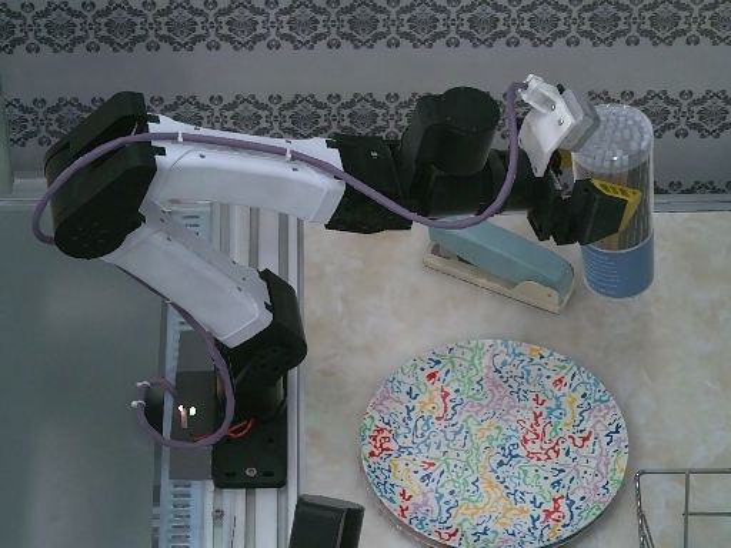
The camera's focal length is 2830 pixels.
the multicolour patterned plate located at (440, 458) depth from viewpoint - 2.67 metres
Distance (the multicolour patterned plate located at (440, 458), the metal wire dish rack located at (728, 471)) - 0.29 metres
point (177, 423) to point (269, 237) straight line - 0.25 metres
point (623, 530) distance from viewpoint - 2.63 metres
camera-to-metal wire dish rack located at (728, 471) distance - 2.54 metres
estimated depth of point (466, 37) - 2.81 metres
